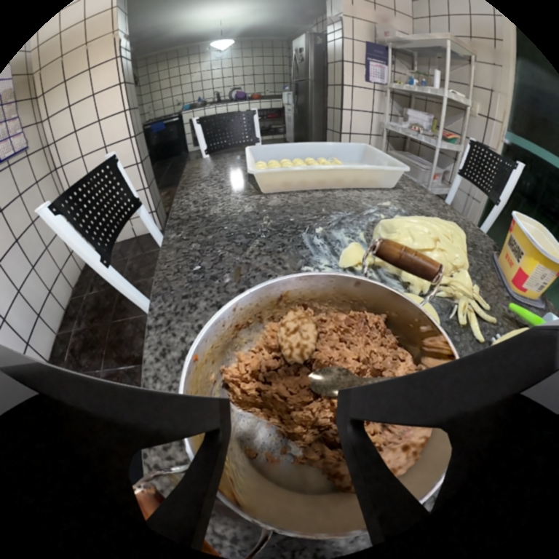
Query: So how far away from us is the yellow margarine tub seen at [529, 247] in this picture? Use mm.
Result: Measured from the camera, the yellow margarine tub seen at [529, 247] is 219 mm away.
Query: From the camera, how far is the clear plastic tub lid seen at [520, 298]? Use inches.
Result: The z-distance from the camera to the clear plastic tub lid seen at [520, 298] is 9.8 in.
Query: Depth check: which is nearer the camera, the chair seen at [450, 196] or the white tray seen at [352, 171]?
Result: Depth-wise, of the chair seen at [450, 196] and the white tray seen at [352, 171], the nearer is the white tray.
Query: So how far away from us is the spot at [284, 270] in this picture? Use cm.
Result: The range from the camera to the spot at [284, 270] is 32.3 cm.
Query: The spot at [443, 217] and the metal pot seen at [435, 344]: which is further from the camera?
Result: Looking at the spot at [443, 217] and the metal pot seen at [435, 344], the one further back is the spot at [443, 217].
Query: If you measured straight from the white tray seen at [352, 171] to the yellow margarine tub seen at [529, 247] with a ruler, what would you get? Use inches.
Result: A straight line from the white tray seen at [352, 171] to the yellow margarine tub seen at [529, 247] would be 15.4 in long.
